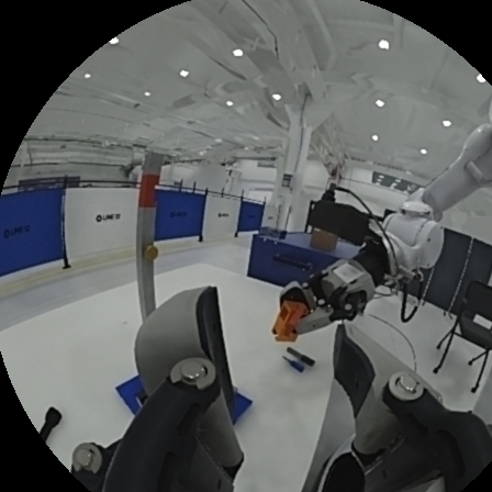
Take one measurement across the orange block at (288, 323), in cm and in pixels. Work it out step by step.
True span ~ 5.9 cm
Endpoints: (280, 341), (299, 302)
Apparent span = sqrt((299 - 280)**2 + (341 - 302)**2) = 43 px
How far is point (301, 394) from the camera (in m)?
0.264
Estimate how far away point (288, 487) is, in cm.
12.1
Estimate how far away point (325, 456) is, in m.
0.625
